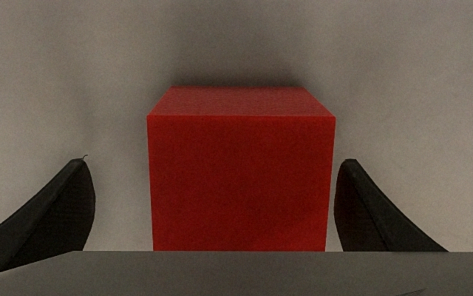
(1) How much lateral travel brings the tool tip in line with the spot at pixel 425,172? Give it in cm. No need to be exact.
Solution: It's 8 centimetres to the right.
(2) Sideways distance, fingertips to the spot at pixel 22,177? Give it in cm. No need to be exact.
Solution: That's 8 centimetres to the left.
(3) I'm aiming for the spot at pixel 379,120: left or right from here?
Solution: Right.
